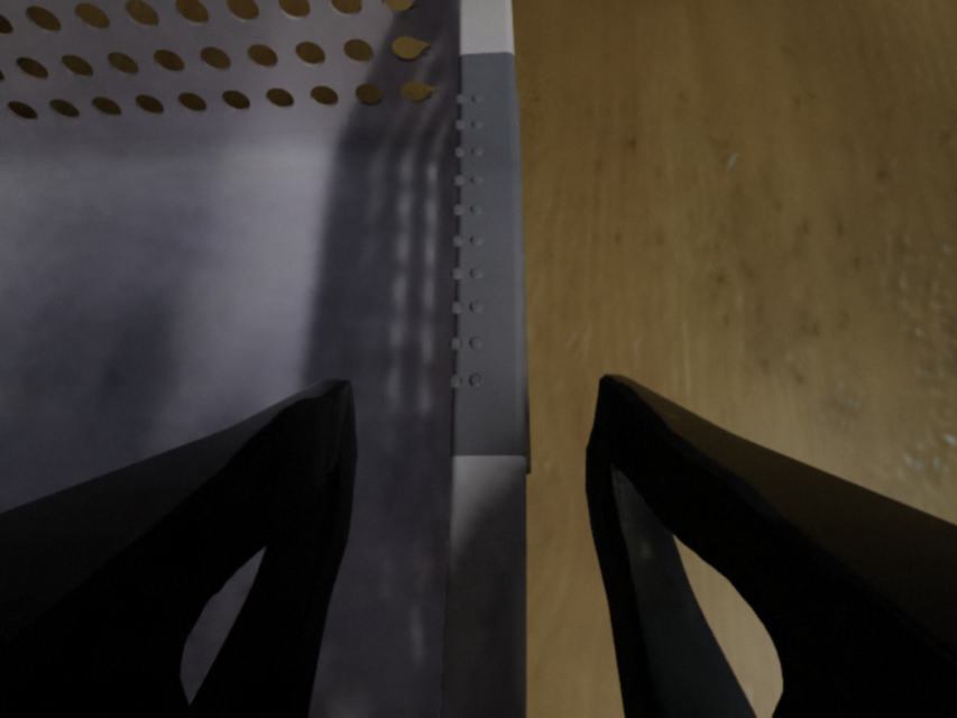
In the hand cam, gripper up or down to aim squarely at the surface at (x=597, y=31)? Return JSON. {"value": "up"}
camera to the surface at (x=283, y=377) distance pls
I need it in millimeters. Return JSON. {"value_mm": 188}
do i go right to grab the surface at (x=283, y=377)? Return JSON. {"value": false}
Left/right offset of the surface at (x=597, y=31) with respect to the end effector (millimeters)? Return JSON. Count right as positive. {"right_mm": 51}
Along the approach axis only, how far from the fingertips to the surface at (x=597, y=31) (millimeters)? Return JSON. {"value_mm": 191}
